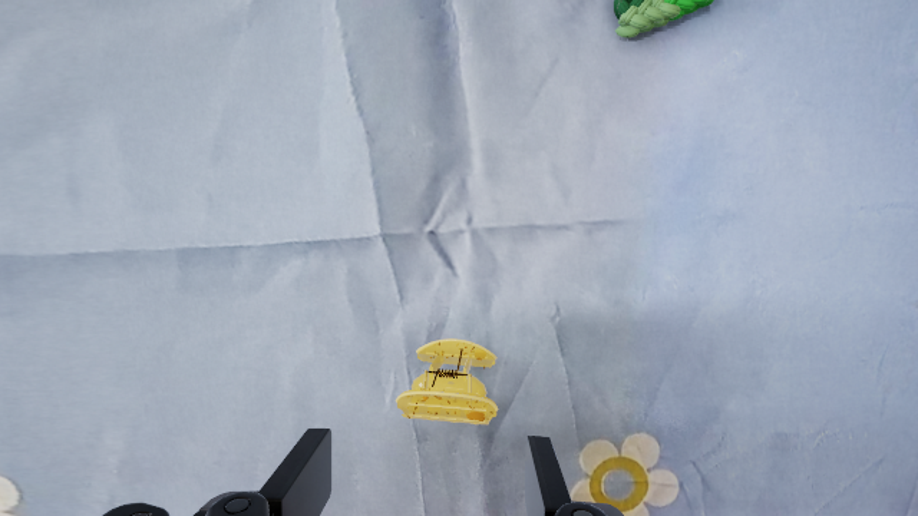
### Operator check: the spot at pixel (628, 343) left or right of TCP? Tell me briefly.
My answer: right.

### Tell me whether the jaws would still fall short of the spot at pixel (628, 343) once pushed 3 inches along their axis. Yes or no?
no

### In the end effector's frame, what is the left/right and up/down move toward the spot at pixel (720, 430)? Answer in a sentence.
Go 4.7 inches to the right and 0.7 inches down.

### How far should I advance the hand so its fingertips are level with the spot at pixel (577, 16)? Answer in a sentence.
It's 2.4 inches.

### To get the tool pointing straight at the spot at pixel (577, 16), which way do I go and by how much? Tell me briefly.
2.2 inches to the right and 6.1 inches up.

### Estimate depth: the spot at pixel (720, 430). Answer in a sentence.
It's roughly 8.2 inches from the lens.

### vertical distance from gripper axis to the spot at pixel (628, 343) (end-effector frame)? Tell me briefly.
0.8 inches up in the tool frame.

